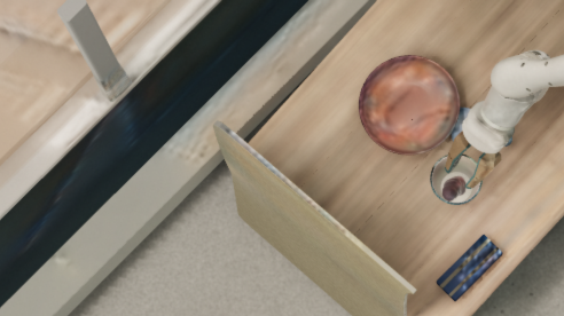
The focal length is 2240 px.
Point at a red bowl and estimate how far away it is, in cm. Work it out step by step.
Location: (416, 103)
Endpoints: (373, 140), (444, 69)
Apparent span = √((444 − 373)² + (140 − 69)²) = 100 px
Real span ≈ 20.6 cm
Distance from the camera = focal length × real span / apparent span = 2240 × 20.6 / 100 = 461.4 cm
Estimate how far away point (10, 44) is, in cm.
428.9
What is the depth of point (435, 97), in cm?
460.4
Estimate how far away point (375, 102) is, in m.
4.602
